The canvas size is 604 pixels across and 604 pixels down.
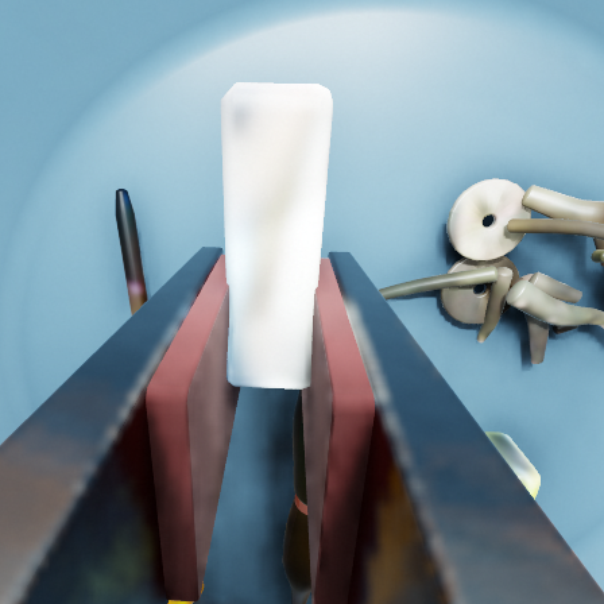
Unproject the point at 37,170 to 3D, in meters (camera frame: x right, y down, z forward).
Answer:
(-0.066, -0.032, 0.108)

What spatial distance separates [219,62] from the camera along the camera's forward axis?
10.5cm

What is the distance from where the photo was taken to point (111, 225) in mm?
116

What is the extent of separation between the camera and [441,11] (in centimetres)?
10.3

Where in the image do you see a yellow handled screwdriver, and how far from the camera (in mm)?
(132, 248), 113 mm

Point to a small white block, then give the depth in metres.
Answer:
(271, 341), 0.055 metres

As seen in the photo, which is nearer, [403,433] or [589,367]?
[403,433]

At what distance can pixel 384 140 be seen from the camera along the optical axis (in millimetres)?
112

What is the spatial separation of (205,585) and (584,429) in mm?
144

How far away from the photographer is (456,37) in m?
0.105

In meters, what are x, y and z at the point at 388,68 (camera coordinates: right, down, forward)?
(0.019, -0.052, 0.106)

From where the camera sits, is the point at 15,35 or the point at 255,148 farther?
the point at 15,35

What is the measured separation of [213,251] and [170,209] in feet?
0.178

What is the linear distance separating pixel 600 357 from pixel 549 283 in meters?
0.041

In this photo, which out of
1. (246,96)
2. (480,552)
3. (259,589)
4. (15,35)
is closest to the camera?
(480,552)

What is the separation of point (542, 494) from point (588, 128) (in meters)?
0.111

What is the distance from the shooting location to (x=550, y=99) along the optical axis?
11.0 centimetres

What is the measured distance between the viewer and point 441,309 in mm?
127

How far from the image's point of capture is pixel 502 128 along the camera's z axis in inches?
4.39
